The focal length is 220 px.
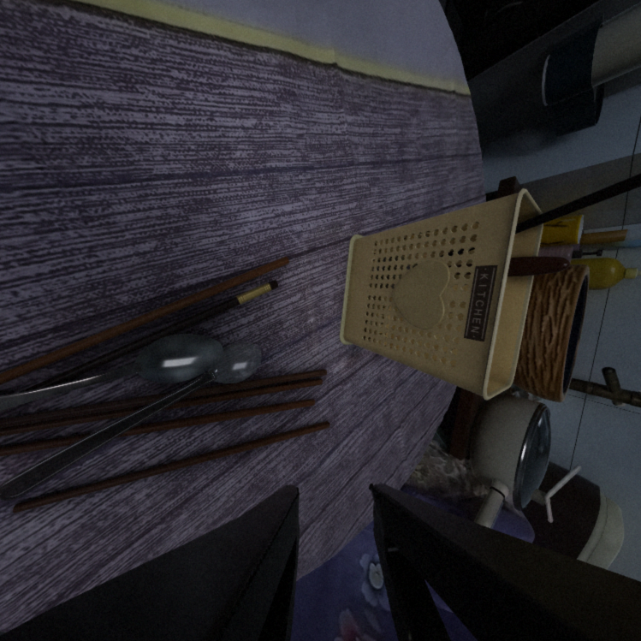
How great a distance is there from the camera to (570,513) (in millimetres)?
636

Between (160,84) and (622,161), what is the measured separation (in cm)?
92.6

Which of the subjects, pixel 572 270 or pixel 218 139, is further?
pixel 572 270

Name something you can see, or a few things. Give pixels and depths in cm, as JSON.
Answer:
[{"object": "translucent spoon", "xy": [236, 355], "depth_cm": 20.3}, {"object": "cooking pan", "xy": [510, 418], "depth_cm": 60.0}, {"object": "brown chopstick", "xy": [176, 423], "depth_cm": 17.7}, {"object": "cookware", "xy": [534, 465], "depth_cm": 56.5}, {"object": "cream plastic utensil holder", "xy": [486, 341], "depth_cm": 15.9}, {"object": "oval bowl metal spoon", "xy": [151, 363], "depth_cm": 16.4}]

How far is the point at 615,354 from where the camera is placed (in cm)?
76.2

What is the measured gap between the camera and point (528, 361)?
1.984ft

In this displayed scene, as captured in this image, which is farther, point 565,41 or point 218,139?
point 565,41

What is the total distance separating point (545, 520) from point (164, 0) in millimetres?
1212

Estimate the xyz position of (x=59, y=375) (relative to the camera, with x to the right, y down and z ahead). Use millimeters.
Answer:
(-162, 33, 135)

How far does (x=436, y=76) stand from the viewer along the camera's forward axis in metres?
0.322

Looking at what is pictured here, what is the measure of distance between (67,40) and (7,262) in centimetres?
12.9

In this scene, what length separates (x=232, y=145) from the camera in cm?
17.8

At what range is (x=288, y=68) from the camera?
19.4 centimetres

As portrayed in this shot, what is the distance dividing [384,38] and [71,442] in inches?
19.06

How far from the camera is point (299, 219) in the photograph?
0.225m

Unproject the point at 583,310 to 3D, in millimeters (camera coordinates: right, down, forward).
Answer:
(864, -37, 752)

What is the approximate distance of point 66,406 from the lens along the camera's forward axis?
142 millimetres

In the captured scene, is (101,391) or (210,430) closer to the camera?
(101,391)
